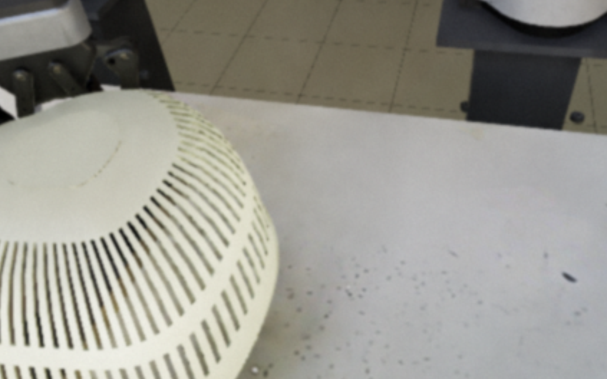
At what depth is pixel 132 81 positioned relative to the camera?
446 mm

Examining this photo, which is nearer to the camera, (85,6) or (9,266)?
(9,266)

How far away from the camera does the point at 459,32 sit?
67.6 centimetres

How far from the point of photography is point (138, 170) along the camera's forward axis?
1.114 ft

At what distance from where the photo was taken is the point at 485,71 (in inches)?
29.59

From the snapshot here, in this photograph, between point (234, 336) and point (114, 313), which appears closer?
point (114, 313)

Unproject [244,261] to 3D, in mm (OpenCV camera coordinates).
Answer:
(-37, 45, 371)

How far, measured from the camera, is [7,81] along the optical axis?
431 millimetres

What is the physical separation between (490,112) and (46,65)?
0.594m

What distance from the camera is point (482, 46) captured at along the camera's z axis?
664 mm

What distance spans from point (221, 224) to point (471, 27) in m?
0.468

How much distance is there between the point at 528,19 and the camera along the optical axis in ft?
2.073

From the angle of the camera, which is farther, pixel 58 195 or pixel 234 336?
pixel 234 336

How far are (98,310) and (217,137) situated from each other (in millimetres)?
134

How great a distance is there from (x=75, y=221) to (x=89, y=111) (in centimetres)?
8.5

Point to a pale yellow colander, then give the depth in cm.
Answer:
(125, 154), 34.6 cm

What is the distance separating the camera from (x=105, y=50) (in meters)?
0.436

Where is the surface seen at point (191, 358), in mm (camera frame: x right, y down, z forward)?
(-63, 95, 340)
